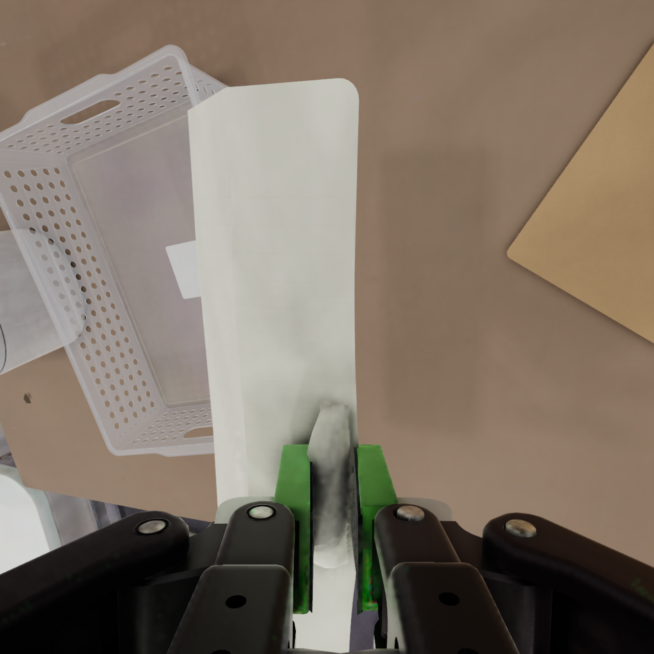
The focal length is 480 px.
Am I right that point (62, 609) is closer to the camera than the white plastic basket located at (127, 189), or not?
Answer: Yes
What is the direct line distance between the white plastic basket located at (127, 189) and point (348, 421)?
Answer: Approximately 396 mm
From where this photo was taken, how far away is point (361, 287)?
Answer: Approximately 393 mm
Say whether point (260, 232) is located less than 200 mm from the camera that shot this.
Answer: Yes
